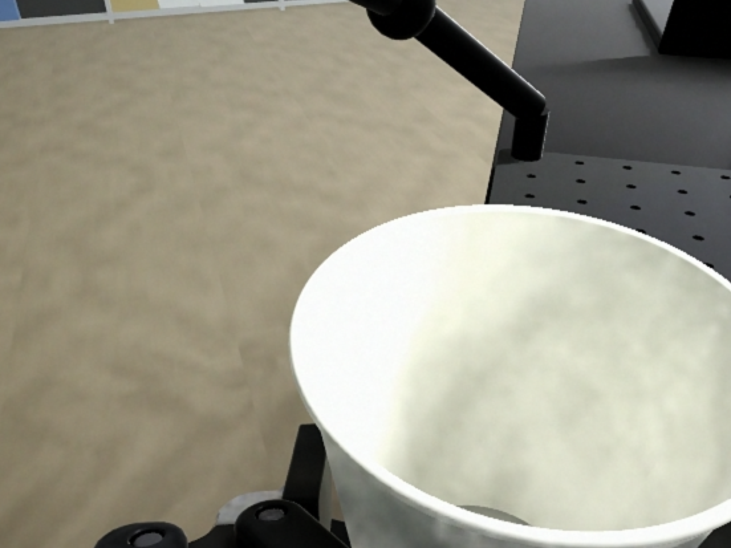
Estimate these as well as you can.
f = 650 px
Query: Find the distance between the white paper cup at 606,437 and the camera.
Result: 16.8 centimeters.
Query: distance from camera to pixel 323,451?
Result: Depth: 13.6 centimeters.
Query: Pixel 681,445 — depth?
Result: Approximately 14.3 centimeters.
Query: Measure the straight-line distance from pixel 561,409 to the white paper cup at 606,437.
Result: My estimate is 1.4 centimeters.
Query: How far into the scene is pixel 569,336, counting from the camera?
Result: Close to 16.7 centimeters.
Query: What distance separates pixel 569,336 from pixel 681,445?
Result: It comes to 3.7 centimeters.
